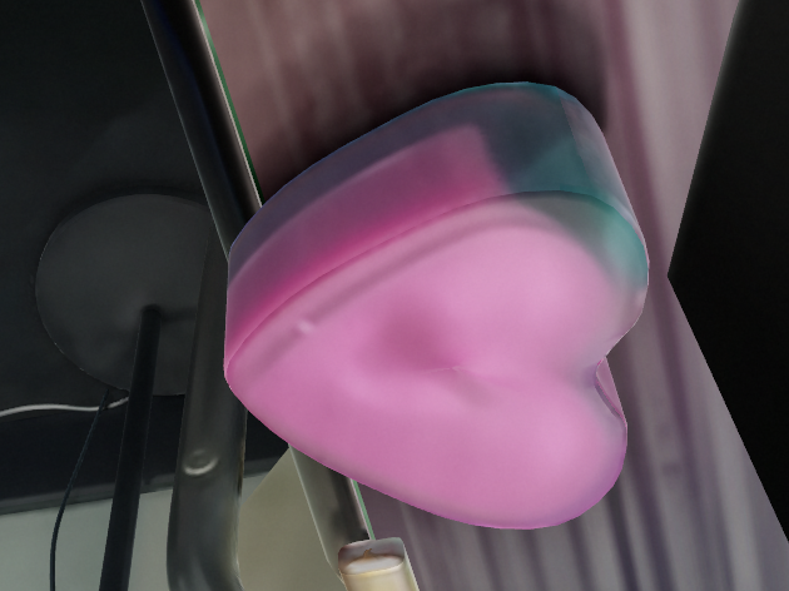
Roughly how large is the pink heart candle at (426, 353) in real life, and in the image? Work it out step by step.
True size ≈ 4.6 cm
Endpoints: (407, 503), (462, 90)
Apparent size = sqrt((462 - 407)^2 + (503 - 90)^2) = 417 px
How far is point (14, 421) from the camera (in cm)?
160.7
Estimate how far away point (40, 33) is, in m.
1.344
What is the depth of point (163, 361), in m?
1.516
